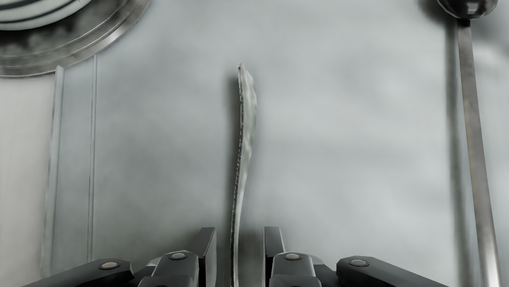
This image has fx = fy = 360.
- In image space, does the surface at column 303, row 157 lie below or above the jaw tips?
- Above.
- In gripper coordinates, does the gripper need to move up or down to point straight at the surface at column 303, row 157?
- Up.
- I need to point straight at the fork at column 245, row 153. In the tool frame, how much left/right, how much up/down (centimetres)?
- Right 0.1 cm and up 3.9 cm.
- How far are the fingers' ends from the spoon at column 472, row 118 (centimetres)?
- 12.9 cm.
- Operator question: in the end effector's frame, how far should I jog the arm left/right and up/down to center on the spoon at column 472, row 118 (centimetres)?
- Right 11.3 cm and up 5.6 cm.
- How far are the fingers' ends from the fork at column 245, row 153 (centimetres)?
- 4.5 cm.
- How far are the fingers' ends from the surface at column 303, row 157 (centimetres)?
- 5.7 cm.
